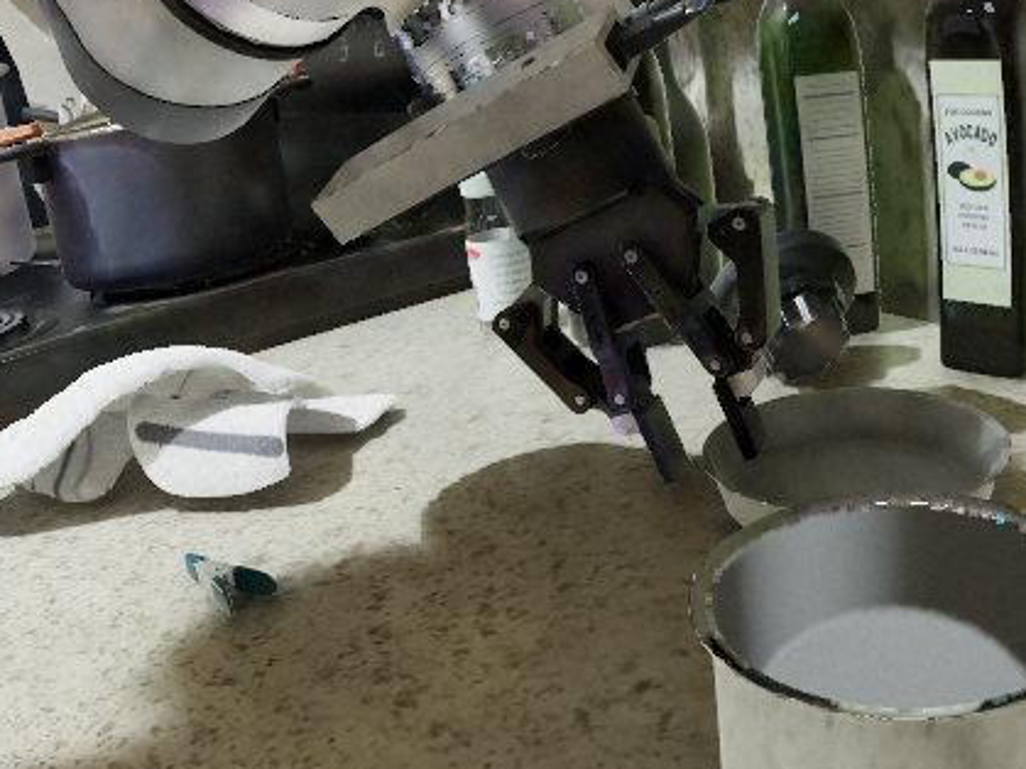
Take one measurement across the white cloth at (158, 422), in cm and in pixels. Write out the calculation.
True size: about 21.4 cm
Opposite edges: (7, 428), (381, 414)
Apparent size = sqrt((381 - 7)^2 + (428 - 414)^2) = 374 px
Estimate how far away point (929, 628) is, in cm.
27.5
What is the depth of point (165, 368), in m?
0.564
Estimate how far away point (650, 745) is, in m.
0.319
